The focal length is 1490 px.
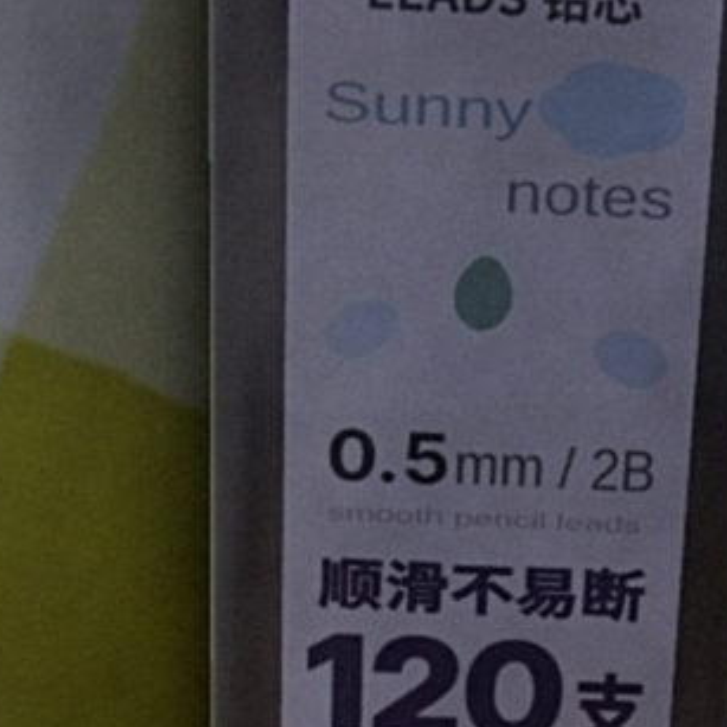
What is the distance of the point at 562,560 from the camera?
0.080m

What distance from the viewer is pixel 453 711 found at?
8.3 cm

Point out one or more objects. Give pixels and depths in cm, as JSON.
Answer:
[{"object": "grey pencil lead case", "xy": [422, 661], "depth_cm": 8.2}]

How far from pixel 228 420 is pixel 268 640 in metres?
0.013

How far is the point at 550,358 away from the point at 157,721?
3.9cm

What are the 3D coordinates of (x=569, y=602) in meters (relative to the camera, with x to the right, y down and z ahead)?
(0.011, 0.013, 0.080)

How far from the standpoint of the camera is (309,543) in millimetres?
81

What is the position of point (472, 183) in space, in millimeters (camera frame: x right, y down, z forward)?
(6, -9, 75)

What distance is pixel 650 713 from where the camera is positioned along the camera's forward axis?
0.081 metres

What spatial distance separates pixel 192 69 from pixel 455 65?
0.067 feet

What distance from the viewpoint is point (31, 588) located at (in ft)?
0.320

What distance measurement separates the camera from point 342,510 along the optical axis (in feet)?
0.264

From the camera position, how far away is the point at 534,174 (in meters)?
0.075

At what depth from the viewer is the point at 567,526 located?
0.079m
